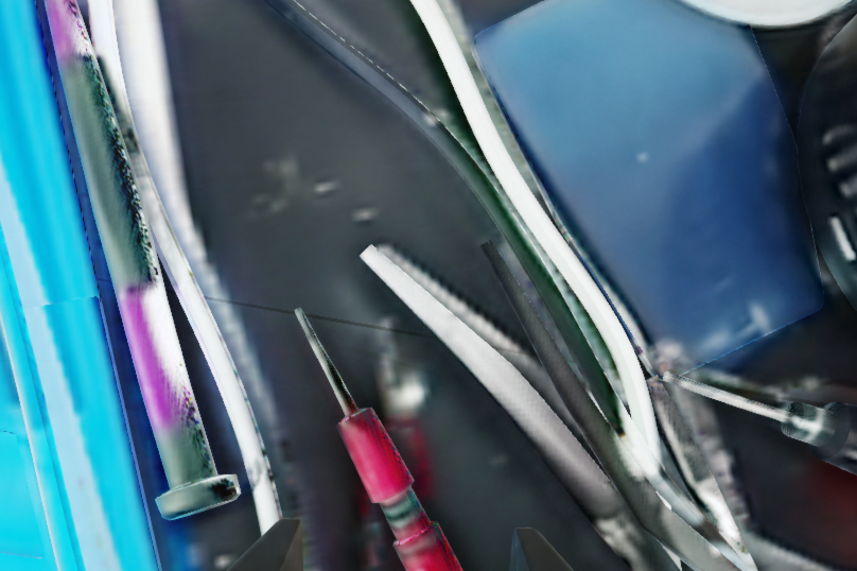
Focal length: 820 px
the dark blue sheet vertical offset from gripper line, end-effector frame	Up: 5 cm.
fingers to the dark blue sheet forward along the approach axis	9 cm.
the dark blue sheet lateral offset from the jaws	Right: 5 cm.
hand lateral shift for the surface at (x=625, y=540)	Right: 4 cm.
shift to point the fingers at the surface at (x=757, y=149)	Right: 7 cm, up: 4 cm.
the surface at (x=757, y=149) along-axis distance ahead of gripper	9 cm.
